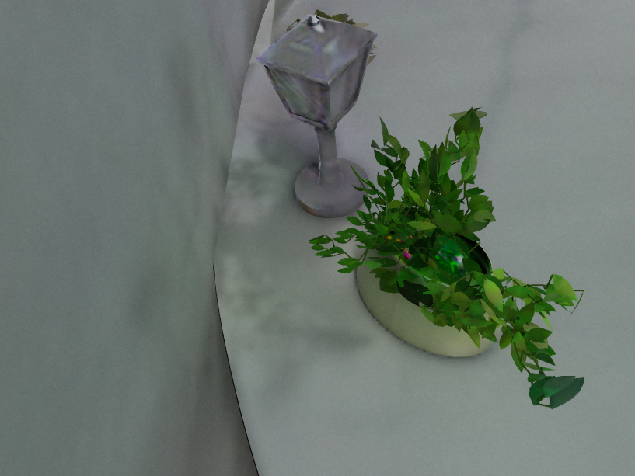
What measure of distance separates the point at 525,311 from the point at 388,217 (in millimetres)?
105

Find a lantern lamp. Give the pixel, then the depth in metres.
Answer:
(302, 81), 0.405 metres

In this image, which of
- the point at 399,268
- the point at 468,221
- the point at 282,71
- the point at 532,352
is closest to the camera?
the point at 532,352

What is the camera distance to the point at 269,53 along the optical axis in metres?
0.403

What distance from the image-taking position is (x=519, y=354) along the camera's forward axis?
29.1cm

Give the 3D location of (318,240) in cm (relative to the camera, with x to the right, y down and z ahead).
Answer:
(0.1, 0.2, 39.0)

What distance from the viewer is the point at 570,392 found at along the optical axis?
26.8cm

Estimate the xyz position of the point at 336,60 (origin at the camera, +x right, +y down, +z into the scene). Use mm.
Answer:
(15, -135, 388)

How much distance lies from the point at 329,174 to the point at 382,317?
0.158m

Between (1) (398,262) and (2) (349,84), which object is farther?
(2) (349,84)

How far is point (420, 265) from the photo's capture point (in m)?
0.380

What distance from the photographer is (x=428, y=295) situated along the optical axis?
1.197 feet

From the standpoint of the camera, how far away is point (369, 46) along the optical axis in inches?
16.47

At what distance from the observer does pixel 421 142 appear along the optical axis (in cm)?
39.2

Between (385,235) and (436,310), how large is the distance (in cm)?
7.9

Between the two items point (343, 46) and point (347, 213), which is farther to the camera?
point (347, 213)

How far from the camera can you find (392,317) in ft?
1.375

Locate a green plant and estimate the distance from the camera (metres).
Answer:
(402, 264), 0.383 metres

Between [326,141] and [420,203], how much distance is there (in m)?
0.167
